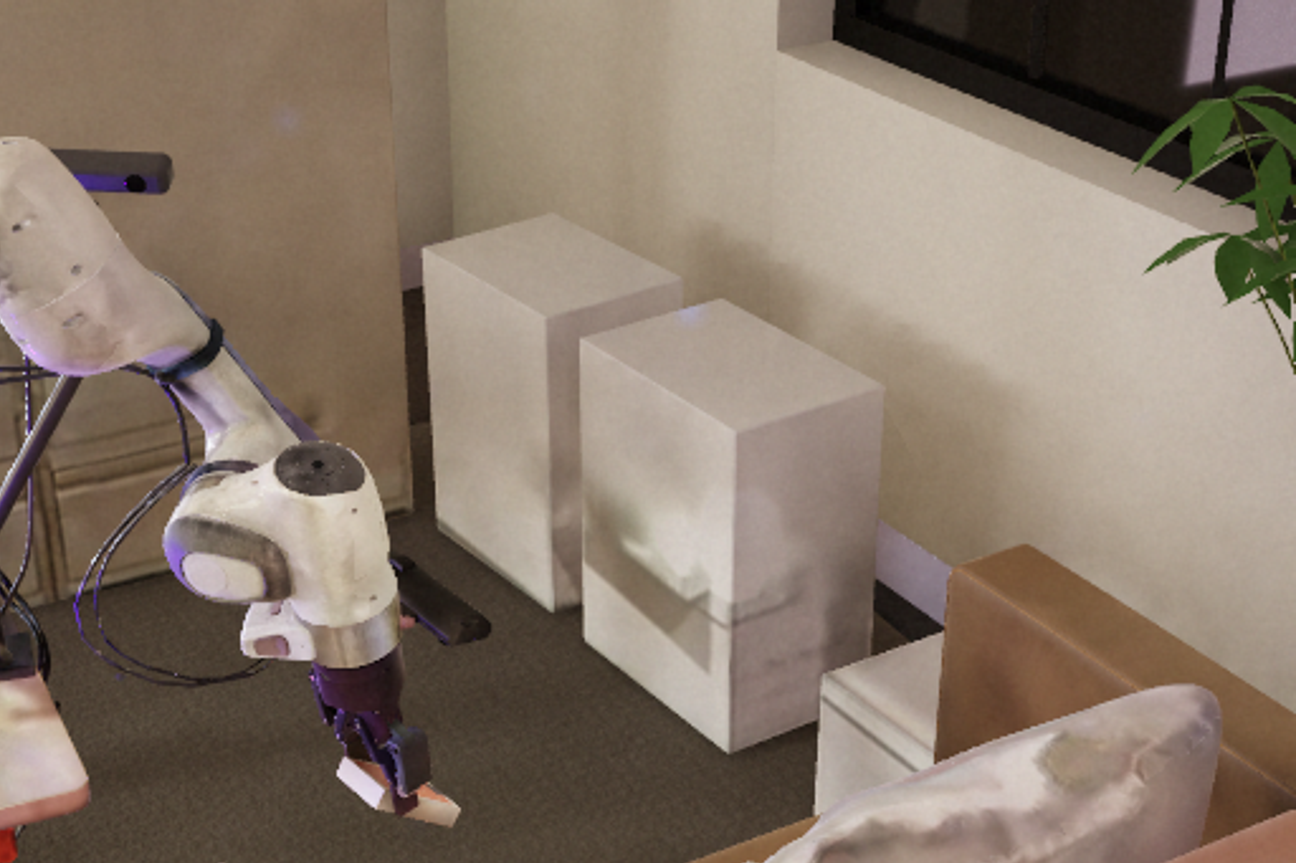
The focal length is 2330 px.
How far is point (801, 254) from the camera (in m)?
3.77
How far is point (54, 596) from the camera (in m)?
3.79
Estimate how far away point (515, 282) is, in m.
3.59
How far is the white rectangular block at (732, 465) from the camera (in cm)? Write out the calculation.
True size ≈ 66.0 cm
Endpoints: (732, 303), (732, 751)
Size in pixels = 751 - 303 = 448 px
Depth = focal length × true size / size in pixels = 2330 × 66.0 / 448 = 343.3 cm
